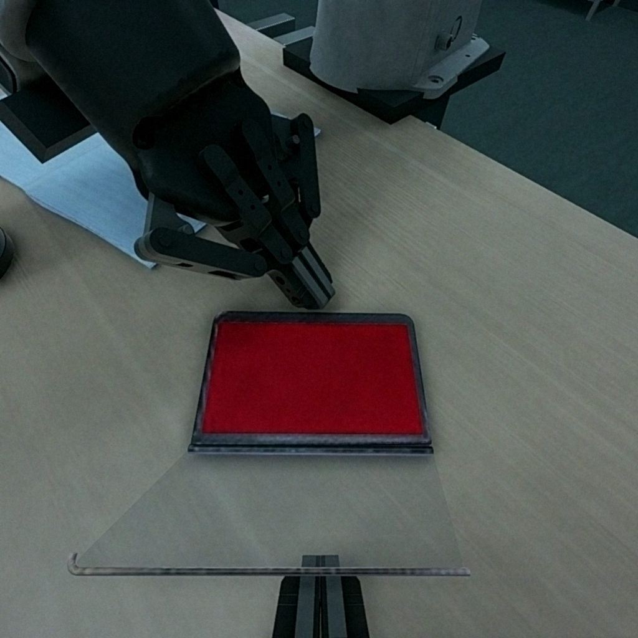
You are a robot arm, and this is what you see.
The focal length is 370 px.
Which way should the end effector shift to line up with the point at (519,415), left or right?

Right

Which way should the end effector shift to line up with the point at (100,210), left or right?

Left

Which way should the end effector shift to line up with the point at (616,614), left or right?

Right

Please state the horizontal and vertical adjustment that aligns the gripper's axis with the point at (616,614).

12.8 centimeters to the right, 3.0 centimeters down

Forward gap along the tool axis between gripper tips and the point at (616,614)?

2.6 centimeters

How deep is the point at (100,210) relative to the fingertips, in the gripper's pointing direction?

15.4 centimeters

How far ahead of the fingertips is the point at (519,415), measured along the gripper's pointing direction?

7.6 centimeters

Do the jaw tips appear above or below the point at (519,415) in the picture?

Below

